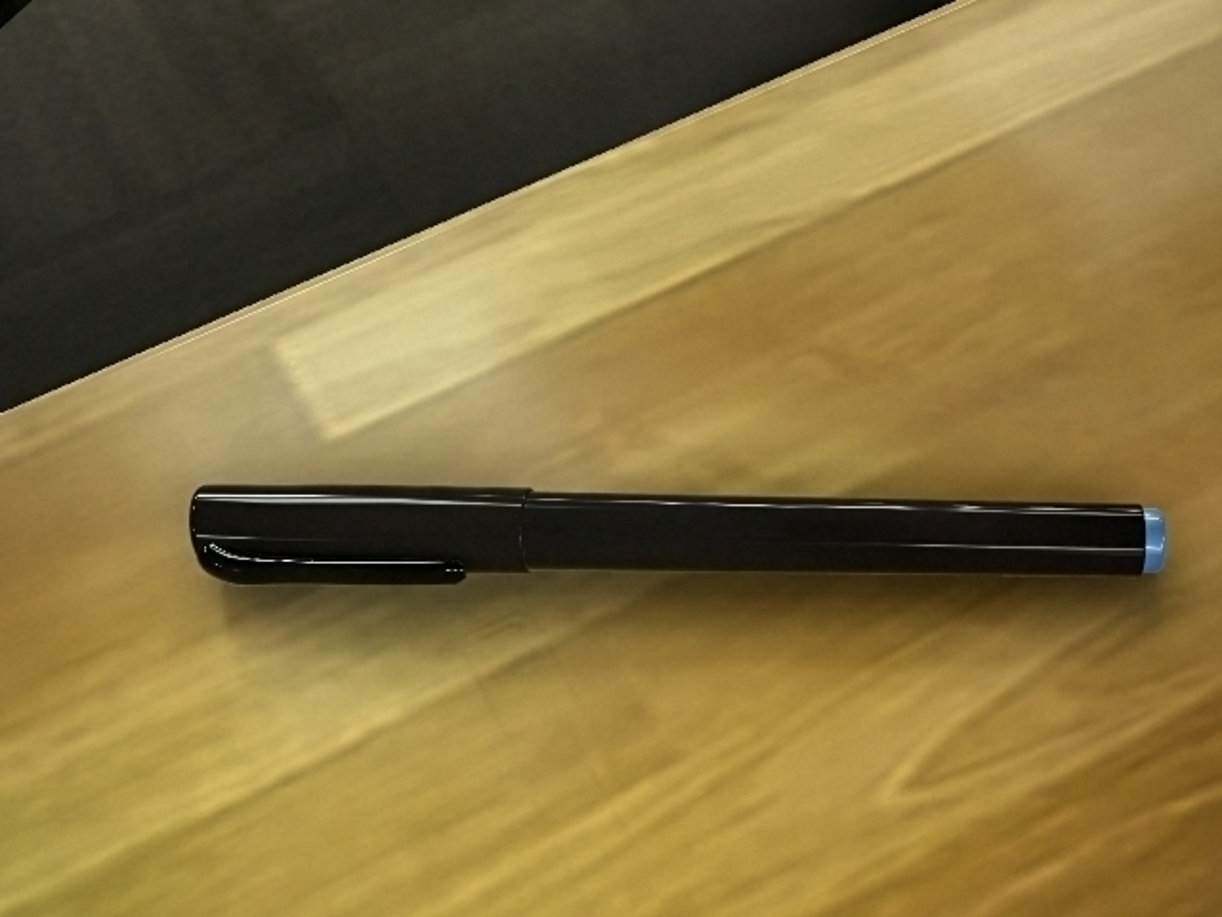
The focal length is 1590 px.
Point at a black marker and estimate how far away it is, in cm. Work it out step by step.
Location: (842, 524)
Edge pixels: (523, 530), (1166, 539)
Size in pixels = sqrt((1166 - 523)^2 + (539 - 530)^2) = 643 px
True size: about 8.8 cm
Depth = focal length * true size / size in pixels = 1590 * 8.8 / 643 = 21.8 cm
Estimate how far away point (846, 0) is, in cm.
157.6
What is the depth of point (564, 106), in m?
1.530
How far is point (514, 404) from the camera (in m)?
0.259
